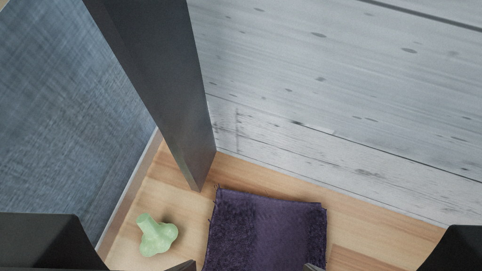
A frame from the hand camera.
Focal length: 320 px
the green vegetable near 161,239 distance from fingertips - 14 cm
pixel 246,204 approach depth from the jaw tips - 13 cm
pixel 294,252 lateral side relative to the gripper - right
